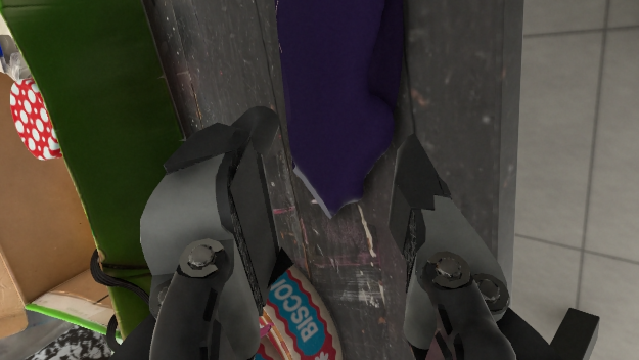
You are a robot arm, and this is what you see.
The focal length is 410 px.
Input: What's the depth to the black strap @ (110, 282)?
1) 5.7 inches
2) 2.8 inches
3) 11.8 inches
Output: 3)
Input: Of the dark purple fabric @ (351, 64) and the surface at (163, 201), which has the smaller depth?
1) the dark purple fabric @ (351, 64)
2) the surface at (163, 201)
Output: 2)
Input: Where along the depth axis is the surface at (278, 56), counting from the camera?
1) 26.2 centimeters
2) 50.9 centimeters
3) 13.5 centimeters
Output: 1)
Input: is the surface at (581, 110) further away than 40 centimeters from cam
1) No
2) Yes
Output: 2)
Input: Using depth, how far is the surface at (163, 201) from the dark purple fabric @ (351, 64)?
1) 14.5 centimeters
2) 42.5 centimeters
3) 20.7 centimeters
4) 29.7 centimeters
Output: 1)
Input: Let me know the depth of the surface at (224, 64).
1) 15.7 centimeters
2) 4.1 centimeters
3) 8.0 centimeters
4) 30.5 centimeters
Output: 4)
